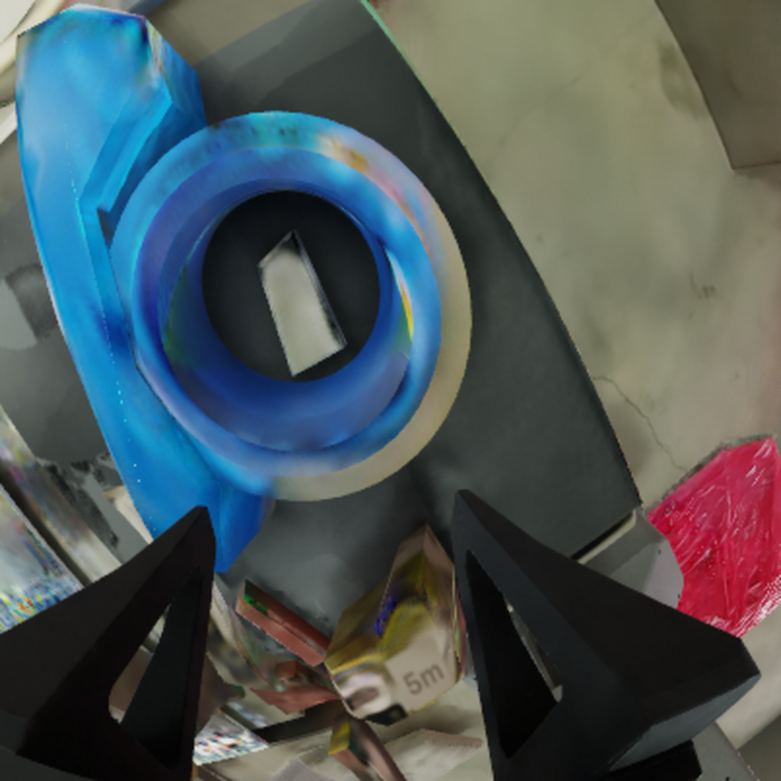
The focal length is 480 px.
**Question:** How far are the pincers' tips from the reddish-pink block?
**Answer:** 12.6 cm.

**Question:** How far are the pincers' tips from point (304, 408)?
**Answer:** 5.0 cm.

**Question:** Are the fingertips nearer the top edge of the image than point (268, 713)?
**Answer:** Yes.

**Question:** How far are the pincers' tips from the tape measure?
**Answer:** 8.0 cm.

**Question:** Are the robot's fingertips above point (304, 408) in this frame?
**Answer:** No.

